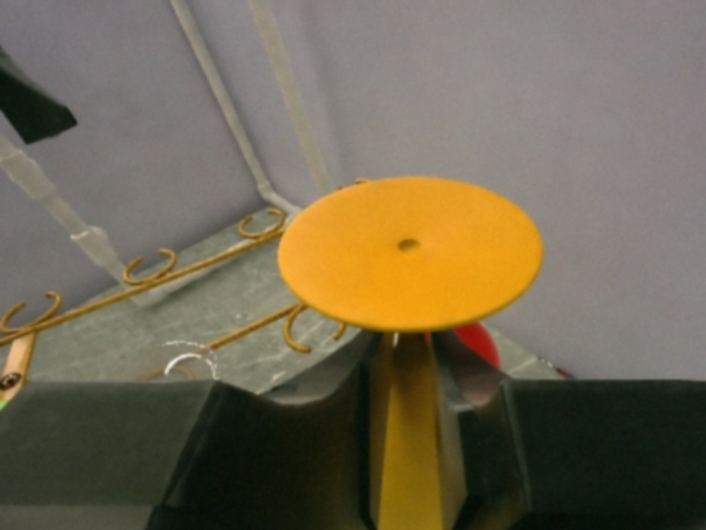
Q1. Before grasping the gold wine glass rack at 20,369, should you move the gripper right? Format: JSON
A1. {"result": false}

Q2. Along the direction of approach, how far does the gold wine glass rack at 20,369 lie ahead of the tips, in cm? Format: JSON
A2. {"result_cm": 0.6}

